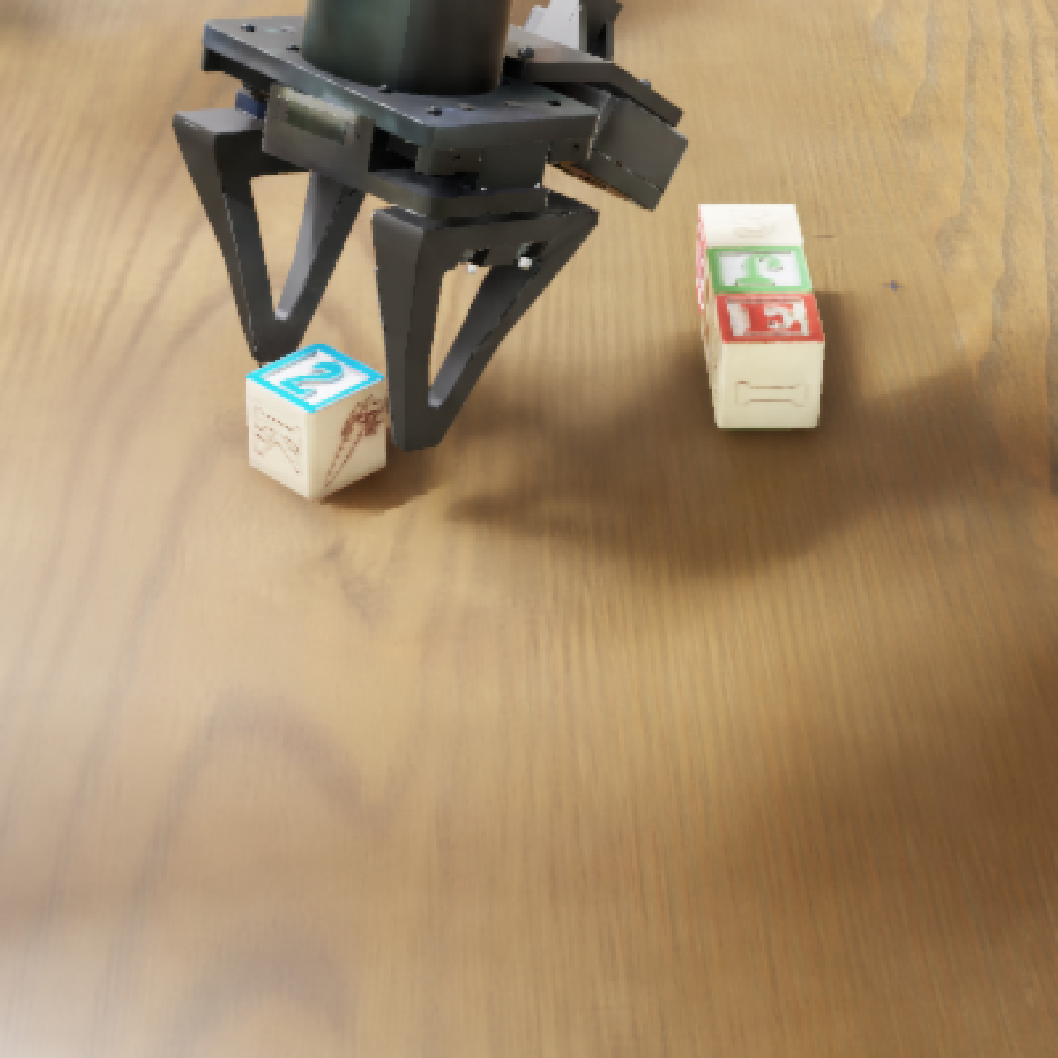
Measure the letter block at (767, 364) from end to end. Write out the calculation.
True size ~ 4.1 cm
Endpoints: (767, 294), (767, 427)
Size in the image = 427 - 294 = 133 px
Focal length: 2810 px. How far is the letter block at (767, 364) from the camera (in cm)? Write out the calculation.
Distance = focal length * true size / size in the image = 2810 * 4.1 / 133 = 86.6 cm
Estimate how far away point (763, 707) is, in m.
0.72
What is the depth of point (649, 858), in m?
0.68
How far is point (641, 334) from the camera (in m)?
0.89
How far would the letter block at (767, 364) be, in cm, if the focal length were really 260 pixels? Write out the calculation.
Distance = focal length * true size / size in the image = 260 * 4.1 / 133 = 8.0 cm
